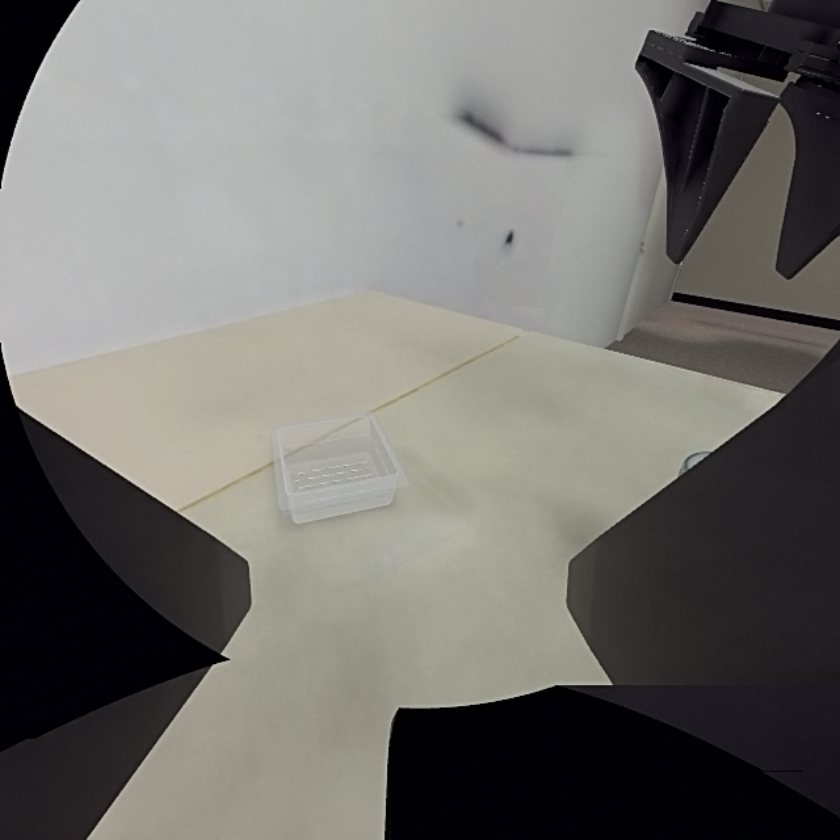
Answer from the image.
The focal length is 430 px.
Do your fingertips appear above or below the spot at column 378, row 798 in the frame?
The fingertips appear above the spot at column 378, row 798 in the frame.

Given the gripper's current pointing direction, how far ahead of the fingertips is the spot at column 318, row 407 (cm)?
Still 41.1 centimetres.

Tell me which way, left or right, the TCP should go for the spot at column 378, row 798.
Left, judging by the image.

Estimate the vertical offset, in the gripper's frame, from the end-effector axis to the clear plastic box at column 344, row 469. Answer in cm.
Shift 6.3 centimetres down.

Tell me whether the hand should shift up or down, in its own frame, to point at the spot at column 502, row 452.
It's down.

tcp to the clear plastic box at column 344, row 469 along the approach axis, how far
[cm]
Looks like 29.8 centimetres.

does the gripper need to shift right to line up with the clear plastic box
no

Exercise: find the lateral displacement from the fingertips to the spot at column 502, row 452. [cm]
It's 8.7 centimetres right.

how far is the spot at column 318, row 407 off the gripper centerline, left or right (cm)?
11.8 centimetres left, approximately.

